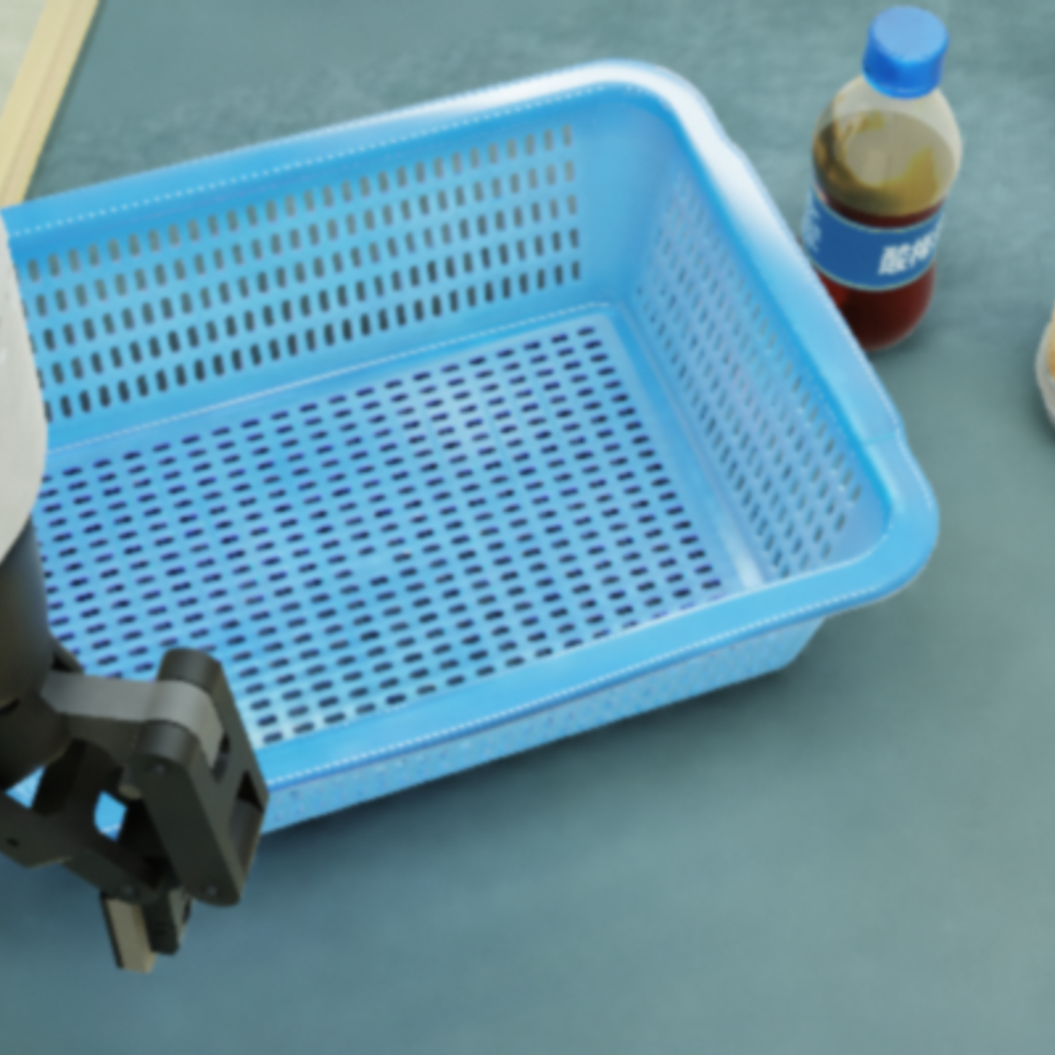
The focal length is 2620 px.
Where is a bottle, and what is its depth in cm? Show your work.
Location: (869, 164)
Edge pixels: (807, 201), (938, 227)
Size in the image = √((938 - 807)² + (227 - 201)²) = 134 px
Physical size ≈ 5.3 cm
Distance from the camera = focal length × physical size / size in the image = 2620 × 5.3 / 134 = 103.6 cm
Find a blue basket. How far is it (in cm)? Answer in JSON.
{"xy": [600, 106], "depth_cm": 103.2}
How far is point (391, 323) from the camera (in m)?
1.065
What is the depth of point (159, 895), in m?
0.548
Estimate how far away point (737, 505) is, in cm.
102.7
